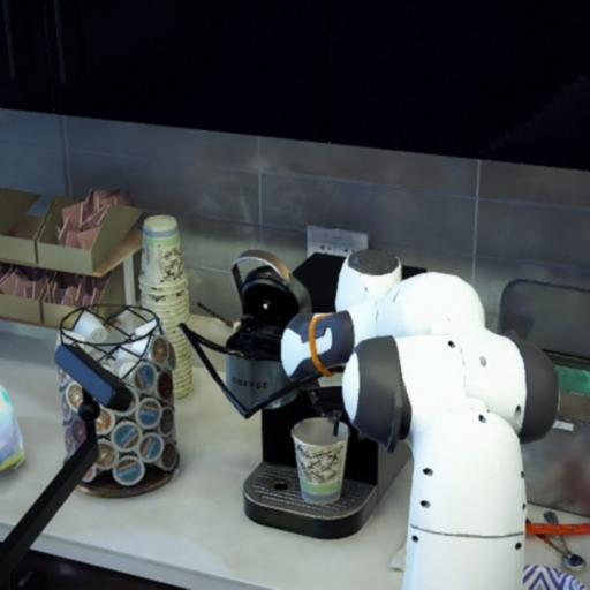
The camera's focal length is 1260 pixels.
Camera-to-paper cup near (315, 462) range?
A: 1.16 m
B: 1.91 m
B
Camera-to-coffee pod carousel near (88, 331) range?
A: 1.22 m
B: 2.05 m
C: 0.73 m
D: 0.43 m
B
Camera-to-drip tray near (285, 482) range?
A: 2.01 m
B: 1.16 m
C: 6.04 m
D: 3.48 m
A
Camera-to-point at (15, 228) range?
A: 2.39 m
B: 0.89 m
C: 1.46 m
A
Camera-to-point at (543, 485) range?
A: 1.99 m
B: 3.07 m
A
